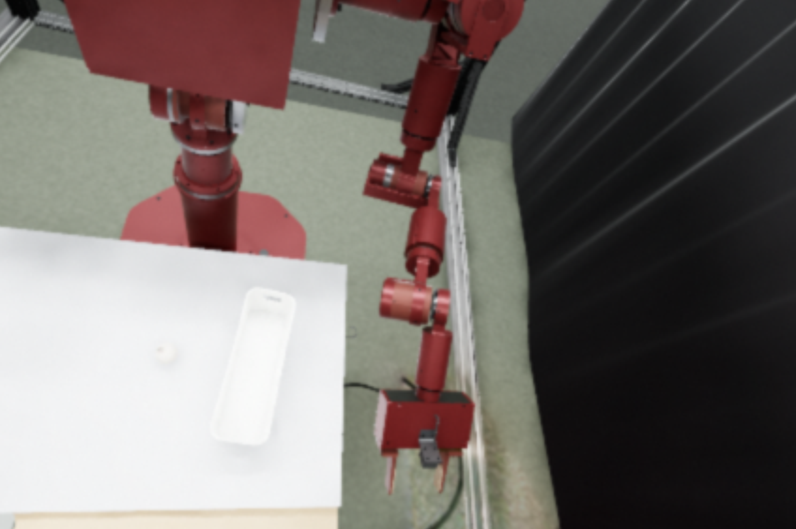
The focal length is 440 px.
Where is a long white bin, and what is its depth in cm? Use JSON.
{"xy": [258, 381], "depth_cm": 88.0}
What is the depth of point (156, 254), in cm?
94.9
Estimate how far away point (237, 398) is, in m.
0.855
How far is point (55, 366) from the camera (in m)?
0.802
